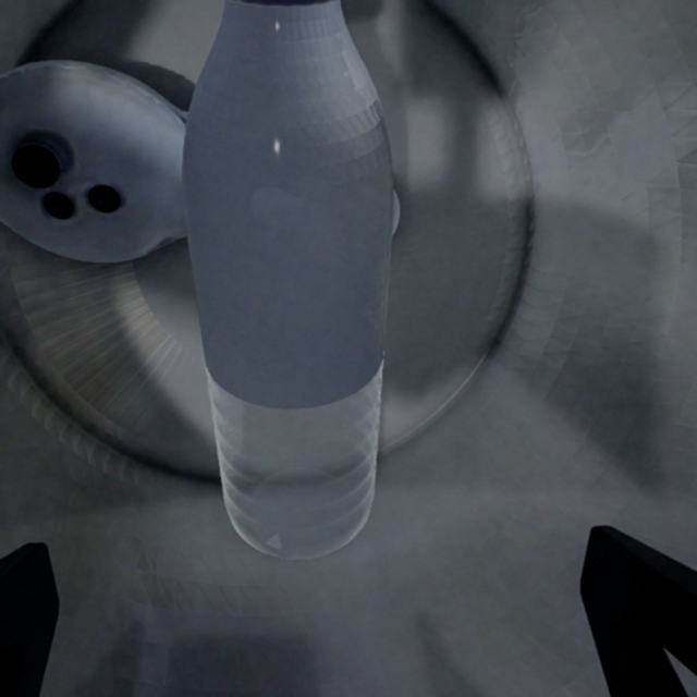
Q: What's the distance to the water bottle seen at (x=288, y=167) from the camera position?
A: ~0.165 m
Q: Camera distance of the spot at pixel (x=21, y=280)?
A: ~0.265 m
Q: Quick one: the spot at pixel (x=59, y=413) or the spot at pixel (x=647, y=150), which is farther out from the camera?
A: the spot at pixel (x=59, y=413)
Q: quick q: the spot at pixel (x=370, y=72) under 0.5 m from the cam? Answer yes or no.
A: yes
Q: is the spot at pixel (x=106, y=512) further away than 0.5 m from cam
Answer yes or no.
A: no
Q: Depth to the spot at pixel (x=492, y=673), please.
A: ~0.203 m
